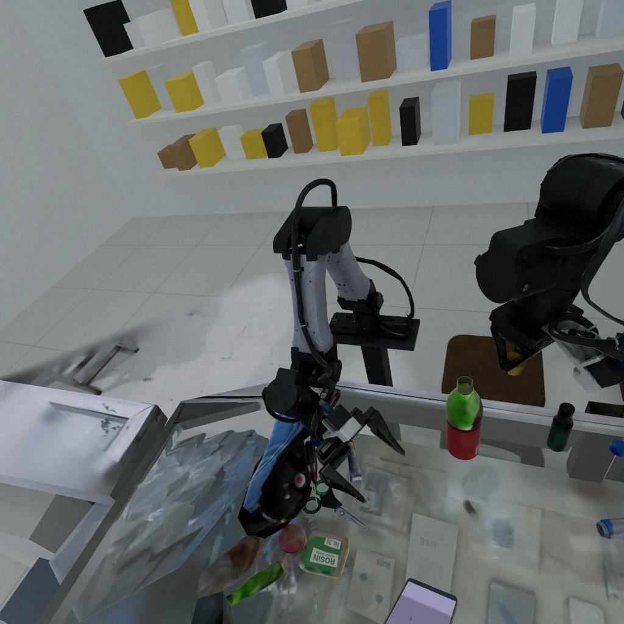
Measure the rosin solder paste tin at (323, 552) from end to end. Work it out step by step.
Actual size ≈ 6.8 cm
Endpoints: (304, 548), (346, 559)
Size in the image = √((346 - 304)² + (559 - 548)²) = 43 px
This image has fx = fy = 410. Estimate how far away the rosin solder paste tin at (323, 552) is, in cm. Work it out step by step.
Distance from the camera = focal length · actual size / size in the image = 410 · 6.8 / 43 = 64.8 cm
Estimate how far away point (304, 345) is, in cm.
70.7
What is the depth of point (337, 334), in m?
1.016
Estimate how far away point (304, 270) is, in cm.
65.3
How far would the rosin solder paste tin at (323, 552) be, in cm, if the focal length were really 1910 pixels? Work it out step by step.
Distance from the camera = focal length · actual size / size in the image = 1910 · 6.8 / 43 = 302.0 cm
